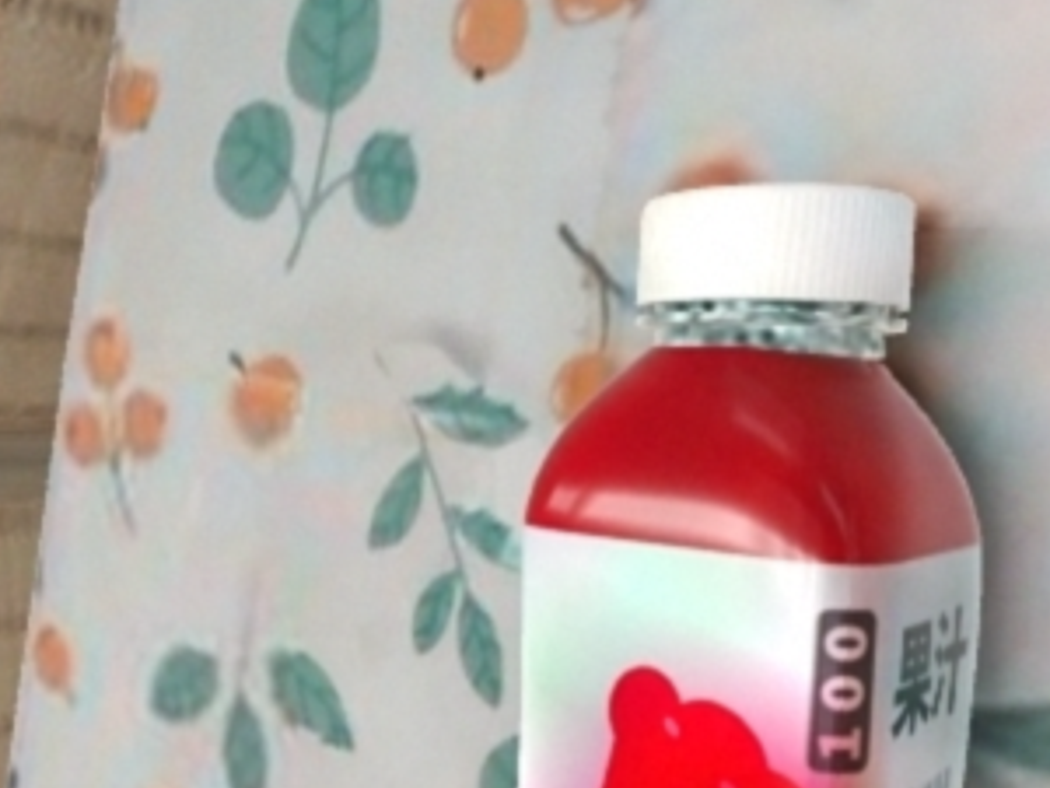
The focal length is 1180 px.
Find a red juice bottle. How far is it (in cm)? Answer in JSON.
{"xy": [792, 649], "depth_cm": 15.8}
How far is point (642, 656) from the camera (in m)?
0.173
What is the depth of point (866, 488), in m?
0.158
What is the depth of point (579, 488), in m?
0.179
